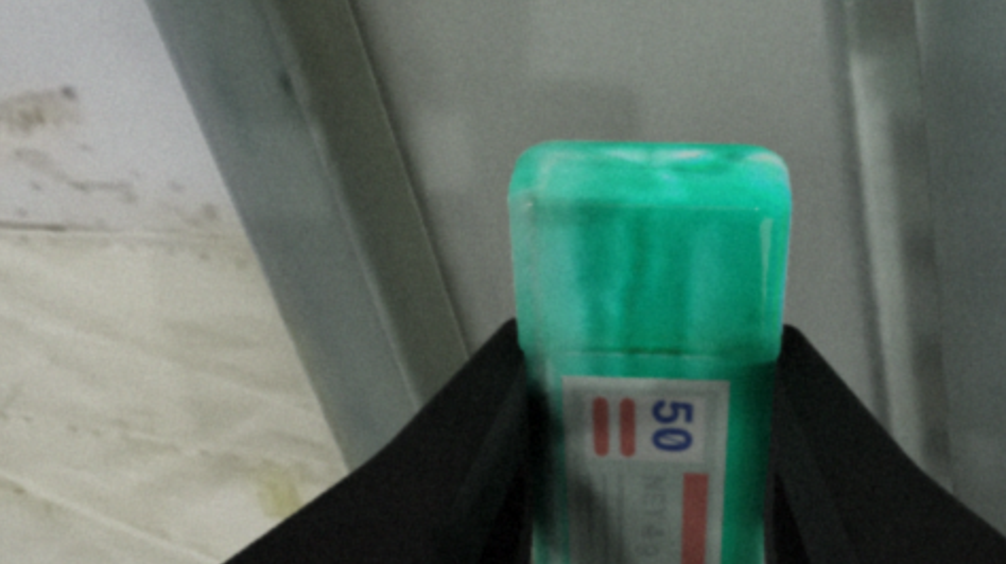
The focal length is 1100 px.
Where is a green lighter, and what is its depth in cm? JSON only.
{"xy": [658, 562], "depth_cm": 11.6}
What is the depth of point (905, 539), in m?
0.070
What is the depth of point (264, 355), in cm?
22.6
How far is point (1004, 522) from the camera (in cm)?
16.5
